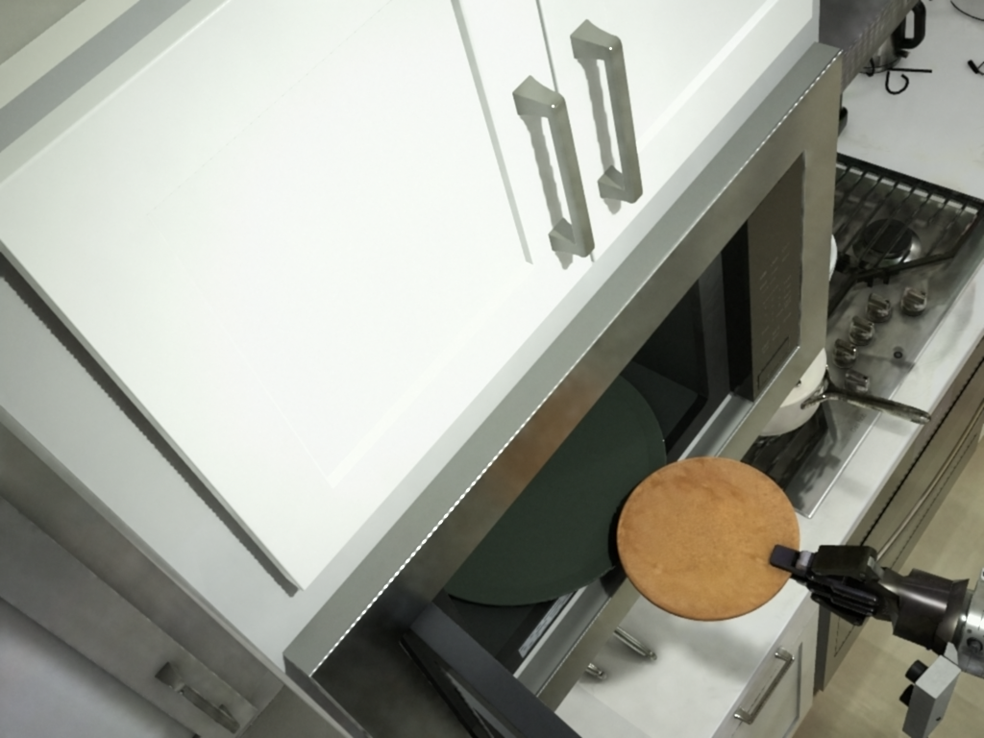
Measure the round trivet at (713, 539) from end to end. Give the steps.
Actual size ≈ 18.4 cm
Endpoints: (616, 539), (799, 539)
Apparent size = 799 − 616 = 183 px
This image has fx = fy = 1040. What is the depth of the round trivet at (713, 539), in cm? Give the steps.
Distance from the camera = focal length × actual size / apparent size = 1040 × 18.4 / 183 = 104.6 cm
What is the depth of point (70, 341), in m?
0.505
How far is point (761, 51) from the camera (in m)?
0.899
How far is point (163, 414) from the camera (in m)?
0.546
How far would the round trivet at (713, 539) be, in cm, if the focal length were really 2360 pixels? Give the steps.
Distance from the camera = focal length × actual size / apparent size = 2360 × 18.4 / 183 = 237.3 cm
